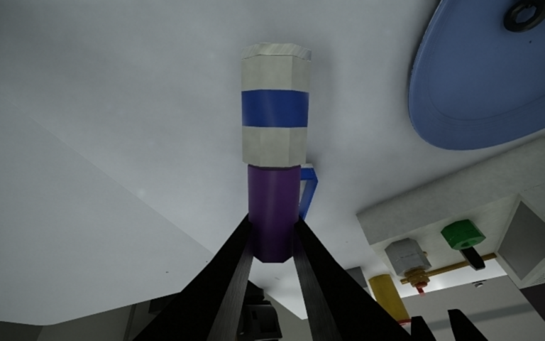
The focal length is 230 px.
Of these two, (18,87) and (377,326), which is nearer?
(377,326)

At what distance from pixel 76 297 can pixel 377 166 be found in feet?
2.275

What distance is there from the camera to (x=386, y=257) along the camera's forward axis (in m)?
0.312

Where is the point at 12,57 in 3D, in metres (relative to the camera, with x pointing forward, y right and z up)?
(0.125, -0.144, 0.062)

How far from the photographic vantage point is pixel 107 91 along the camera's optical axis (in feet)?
0.476

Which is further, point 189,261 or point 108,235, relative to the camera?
point 189,261

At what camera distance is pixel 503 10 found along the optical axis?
0.138m

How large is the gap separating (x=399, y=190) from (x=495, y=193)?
86mm

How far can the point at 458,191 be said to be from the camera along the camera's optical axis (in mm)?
253

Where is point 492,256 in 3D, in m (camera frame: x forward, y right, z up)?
(0.361, 0.352, -0.138)

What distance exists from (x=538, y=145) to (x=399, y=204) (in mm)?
145

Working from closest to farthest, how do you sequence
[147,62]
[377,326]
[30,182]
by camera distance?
[377,326] → [147,62] → [30,182]

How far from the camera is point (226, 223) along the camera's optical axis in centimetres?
28.0

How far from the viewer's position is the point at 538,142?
0.776 feet

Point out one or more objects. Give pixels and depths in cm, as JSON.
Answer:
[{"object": "container", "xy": [269, 106], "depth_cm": 8.7}, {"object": "ring", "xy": [516, 8], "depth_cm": 13.3}, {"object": "cap", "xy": [272, 231], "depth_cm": 10.3}, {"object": "nut", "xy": [466, 229], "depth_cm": 24.7}]

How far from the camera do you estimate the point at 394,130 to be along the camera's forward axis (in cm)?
20.4

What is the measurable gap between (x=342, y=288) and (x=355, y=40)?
0.468 ft

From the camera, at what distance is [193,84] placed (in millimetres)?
149
